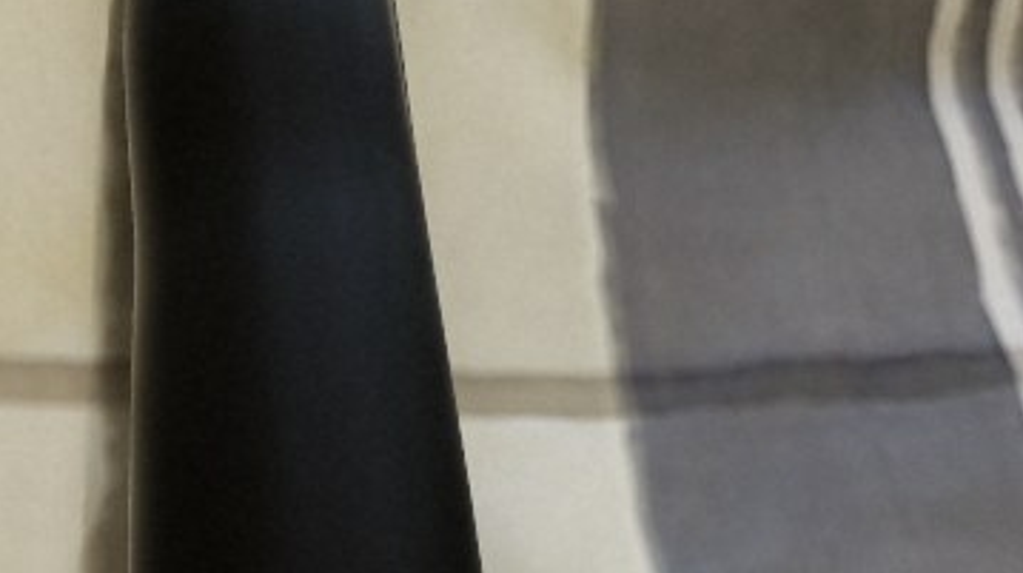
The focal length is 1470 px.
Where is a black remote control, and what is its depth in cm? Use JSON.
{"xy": [337, 434], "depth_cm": 16.6}
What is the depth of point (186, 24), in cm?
20.9
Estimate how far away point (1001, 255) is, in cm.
24.7
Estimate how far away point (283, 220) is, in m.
0.187
